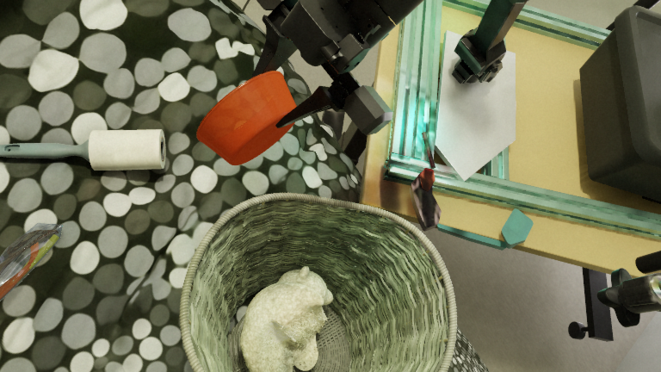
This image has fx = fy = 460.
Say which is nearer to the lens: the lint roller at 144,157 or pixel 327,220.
Pixel 327,220, by the look of it.
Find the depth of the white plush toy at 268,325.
Looks like 60.0 cm.
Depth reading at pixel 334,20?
The depth is 39.2 cm.
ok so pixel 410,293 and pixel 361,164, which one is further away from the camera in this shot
Pixel 361,164 is farther.
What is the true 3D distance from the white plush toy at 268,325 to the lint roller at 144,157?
The distance is about 31.8 cm.
